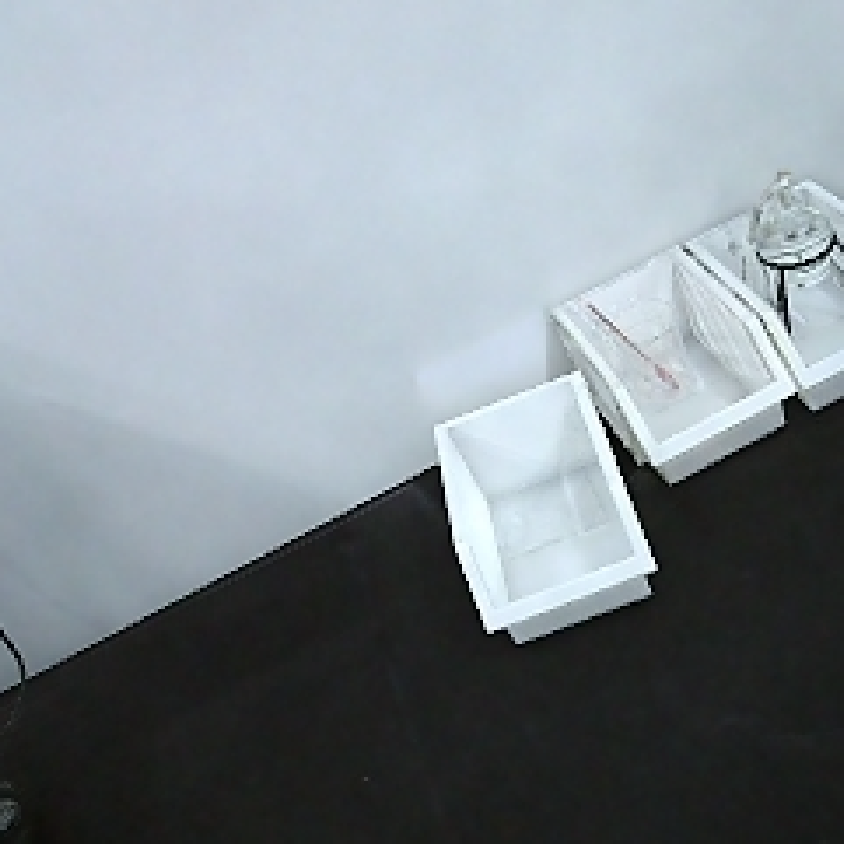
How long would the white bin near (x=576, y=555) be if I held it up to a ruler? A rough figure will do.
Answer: approx. 9 inches
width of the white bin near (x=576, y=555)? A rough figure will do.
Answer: approx. 6 inches
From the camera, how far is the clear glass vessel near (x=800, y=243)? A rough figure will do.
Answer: approx. 43 inches
